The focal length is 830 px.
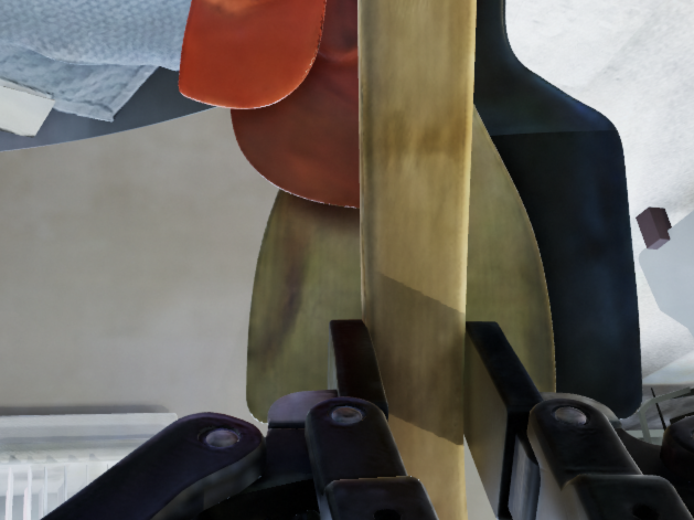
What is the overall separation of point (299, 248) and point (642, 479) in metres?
0.151

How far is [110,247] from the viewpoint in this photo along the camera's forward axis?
88.0cm

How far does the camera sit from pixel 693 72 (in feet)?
6.013

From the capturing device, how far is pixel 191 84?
22.2cm

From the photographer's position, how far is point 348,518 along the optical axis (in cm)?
9.3

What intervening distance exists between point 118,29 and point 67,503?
37.6 centimetres

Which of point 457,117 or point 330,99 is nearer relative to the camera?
point 457,117

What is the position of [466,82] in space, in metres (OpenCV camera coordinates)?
(0.023, -0.035, 0.161)

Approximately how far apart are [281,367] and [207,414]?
11.6 cm

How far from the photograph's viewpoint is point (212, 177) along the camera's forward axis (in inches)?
38.27

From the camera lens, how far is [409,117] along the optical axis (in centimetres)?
16.0

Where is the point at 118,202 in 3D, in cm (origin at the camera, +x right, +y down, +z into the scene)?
(-25.4, -6.4, 91.0)

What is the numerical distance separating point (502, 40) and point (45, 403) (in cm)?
65.8

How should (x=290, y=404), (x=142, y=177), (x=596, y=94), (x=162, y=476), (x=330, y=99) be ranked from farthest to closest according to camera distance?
(x=596, y=94) → (x=142, y=177) → (x=330, y=99) → (x=290, y=404) → (x=162, y=476)

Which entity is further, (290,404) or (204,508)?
(290,404)

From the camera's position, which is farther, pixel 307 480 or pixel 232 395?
pixel 232 395

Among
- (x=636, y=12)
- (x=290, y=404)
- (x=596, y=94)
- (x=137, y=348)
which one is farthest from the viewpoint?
(x=596, y=94)

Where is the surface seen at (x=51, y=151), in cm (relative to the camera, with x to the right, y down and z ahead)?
(-33.0, -12.1, 91.0)

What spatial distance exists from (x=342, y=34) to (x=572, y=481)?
149mm

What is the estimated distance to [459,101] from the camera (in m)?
0.161

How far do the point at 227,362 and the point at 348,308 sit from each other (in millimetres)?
646

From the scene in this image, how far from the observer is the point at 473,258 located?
23.5cm

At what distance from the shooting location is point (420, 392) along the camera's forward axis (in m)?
0.161
